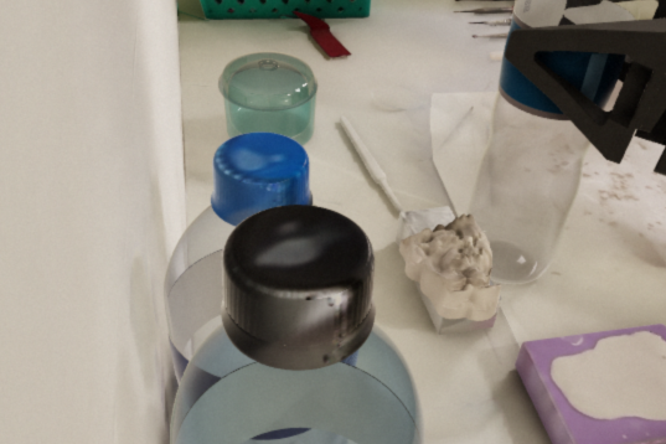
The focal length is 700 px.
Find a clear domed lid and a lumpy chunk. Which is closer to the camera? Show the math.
Clear domed lid: pixel (297, 79), depth ≈ 53.5 cm
Lumpy chunk: pixel (439, 257), depth ≈ 41.6 cm
Comparison: 41.6 < 53.5
Answer: lumpy chunk
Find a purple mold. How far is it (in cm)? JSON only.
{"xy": [629, 435], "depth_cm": 35.2}
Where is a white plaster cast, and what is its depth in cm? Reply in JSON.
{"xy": [613, 375], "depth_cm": 38.0}
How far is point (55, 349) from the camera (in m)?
0.080
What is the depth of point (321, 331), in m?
0.133
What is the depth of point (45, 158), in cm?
8.4
